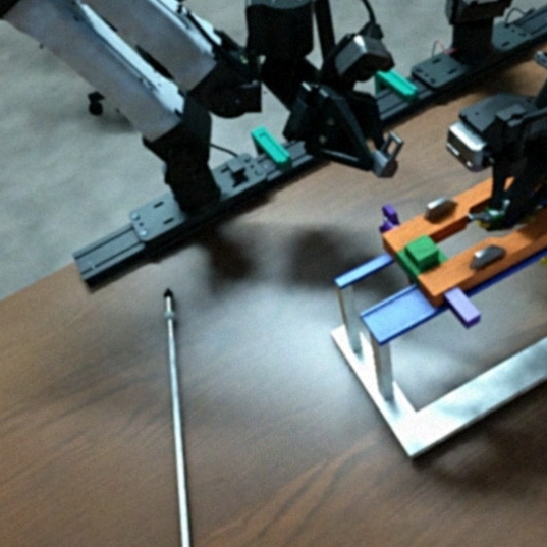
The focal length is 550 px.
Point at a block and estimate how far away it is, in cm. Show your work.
Position in the image: (431, 255)
Endpoints: (405, 272), (435, 244)
Span in the image = √((435 - 405)² + (272 - 244)²) = 41 px
Physical span ≈ 3.8 cm
Depth = focal length · physical span / span in the image = 550 · 3.8 / 41 = 51.0 cm
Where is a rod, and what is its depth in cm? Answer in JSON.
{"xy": [169, 294], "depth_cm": 72.3}
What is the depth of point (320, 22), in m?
0.737
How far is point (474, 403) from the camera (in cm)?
57.5
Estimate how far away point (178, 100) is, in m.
0.674
